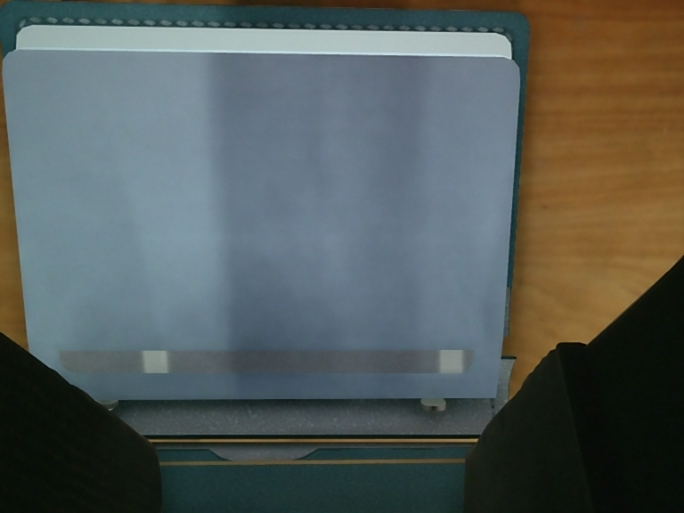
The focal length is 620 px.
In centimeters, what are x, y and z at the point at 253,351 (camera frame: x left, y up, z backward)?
(1.8, -2.0, -12.9)

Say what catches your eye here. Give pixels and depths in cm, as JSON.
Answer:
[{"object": "silver card", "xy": [400, 362], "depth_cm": 13.1}, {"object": "card holder", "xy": [113, 135], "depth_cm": 11.9}]

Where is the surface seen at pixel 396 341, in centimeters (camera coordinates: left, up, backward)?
(-1.1, -1.8, -13.0)

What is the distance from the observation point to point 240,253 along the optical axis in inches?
4.91

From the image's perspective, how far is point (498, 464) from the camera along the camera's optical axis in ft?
0.244

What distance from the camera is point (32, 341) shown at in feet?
0.416

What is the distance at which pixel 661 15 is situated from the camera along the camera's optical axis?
129 millimetres

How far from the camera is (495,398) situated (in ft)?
0.452

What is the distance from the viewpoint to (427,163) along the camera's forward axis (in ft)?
0.401

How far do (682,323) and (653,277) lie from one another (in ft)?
0.361

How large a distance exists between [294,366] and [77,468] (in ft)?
0.218

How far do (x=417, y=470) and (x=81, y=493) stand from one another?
0.063m

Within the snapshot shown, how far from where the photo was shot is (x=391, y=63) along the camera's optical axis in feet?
0.388

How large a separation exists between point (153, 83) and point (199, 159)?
1.6 cm

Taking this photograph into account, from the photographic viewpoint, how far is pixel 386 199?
0.405 feet
